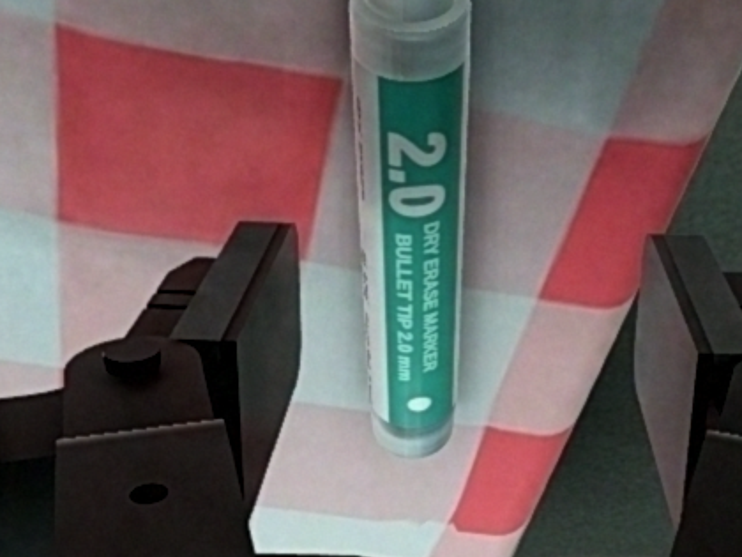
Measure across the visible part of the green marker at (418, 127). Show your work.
Physical size ≈ 1.6 cm
Opposite edges: (355, 127), (466, 127)
Size in pixels = 466 − 355 = 111 px
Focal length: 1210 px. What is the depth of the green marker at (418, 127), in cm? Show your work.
Depth = focal length × physical size ÷ size in pixels = 1210 × 1.6 ÷ 111 = 17.4 cm
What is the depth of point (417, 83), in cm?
16.2
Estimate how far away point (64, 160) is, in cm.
19.2
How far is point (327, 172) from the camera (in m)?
0.20
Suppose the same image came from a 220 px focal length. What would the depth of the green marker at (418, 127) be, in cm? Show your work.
Depth = focal length × physical size ÷ size in pixels = 220 × 1.6 ÷ 111 = 3.2 cm
